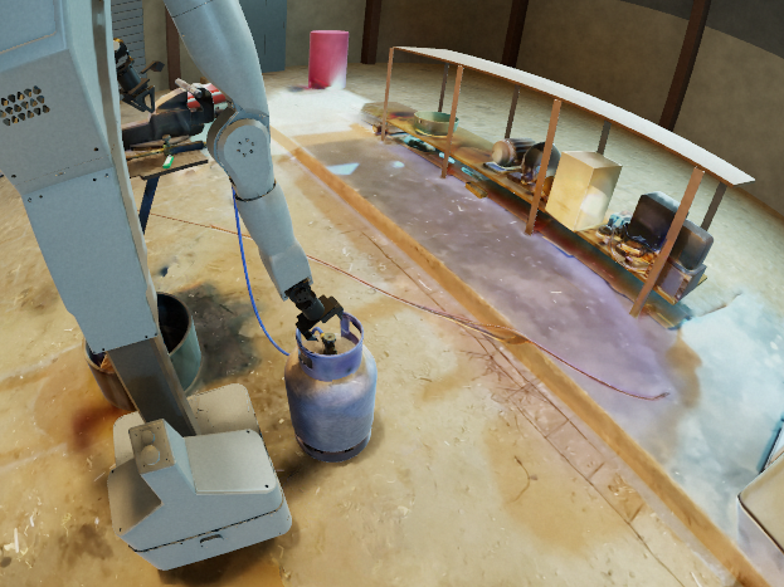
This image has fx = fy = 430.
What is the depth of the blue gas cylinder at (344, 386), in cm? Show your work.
Actual size ≈ 28.7 cm
Edges: (286, 396), (376, 381)
Apparent size = √((376 − 286)² + (396 − 381)²) = 91 px
Distance = focal length × actual size ÷ apparent size = 430 × 28.7 ÷ 91 = 135.6 cm
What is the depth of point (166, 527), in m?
0.901
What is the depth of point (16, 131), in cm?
36.0
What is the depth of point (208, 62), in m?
0.564
